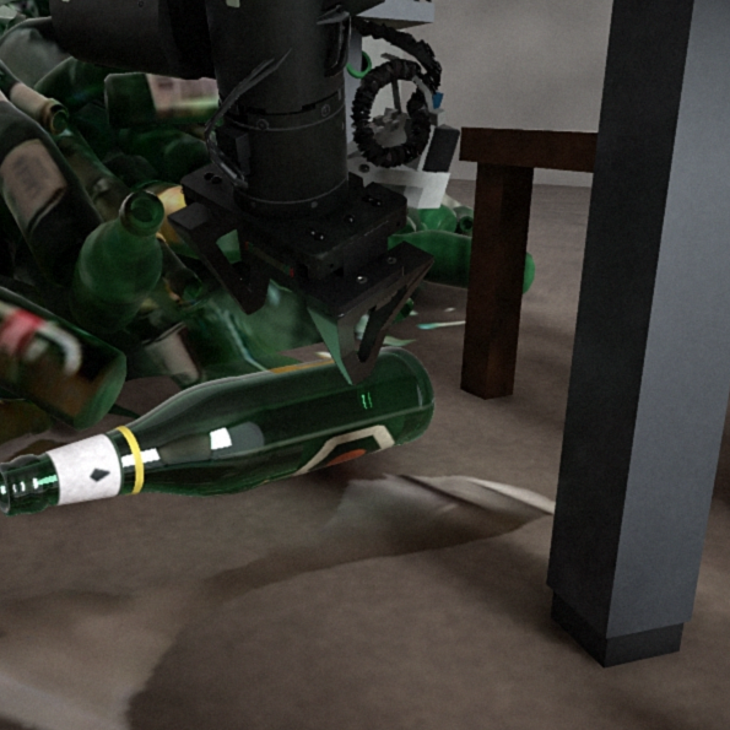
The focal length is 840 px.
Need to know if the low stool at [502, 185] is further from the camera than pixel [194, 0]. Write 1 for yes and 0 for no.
1

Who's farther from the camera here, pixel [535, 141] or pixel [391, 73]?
pixel [535, 141]

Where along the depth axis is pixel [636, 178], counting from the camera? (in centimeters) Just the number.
30.3

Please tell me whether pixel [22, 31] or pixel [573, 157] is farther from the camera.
pixel [22, 31]

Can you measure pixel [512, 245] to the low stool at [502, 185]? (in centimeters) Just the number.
4.7

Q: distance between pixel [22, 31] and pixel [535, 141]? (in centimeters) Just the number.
59.3

